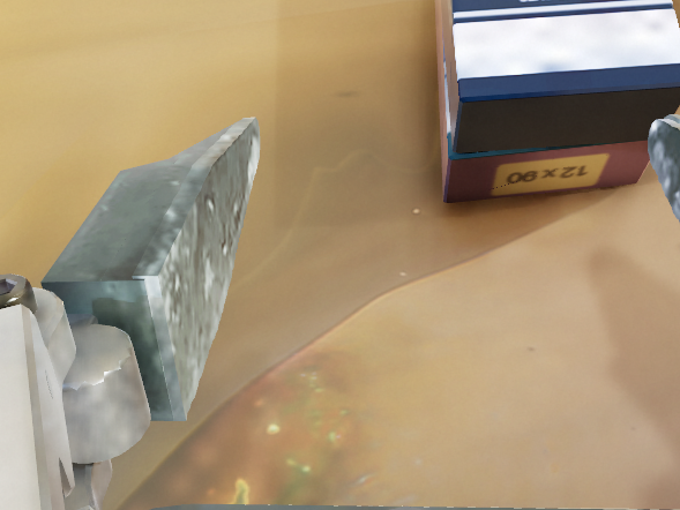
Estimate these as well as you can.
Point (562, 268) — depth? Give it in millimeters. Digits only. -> 202
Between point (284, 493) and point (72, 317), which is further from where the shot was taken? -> point (284, 493)
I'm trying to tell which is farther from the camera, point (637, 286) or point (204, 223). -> point (637, 286)
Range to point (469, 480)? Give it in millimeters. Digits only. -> 179
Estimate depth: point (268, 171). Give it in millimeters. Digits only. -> 222
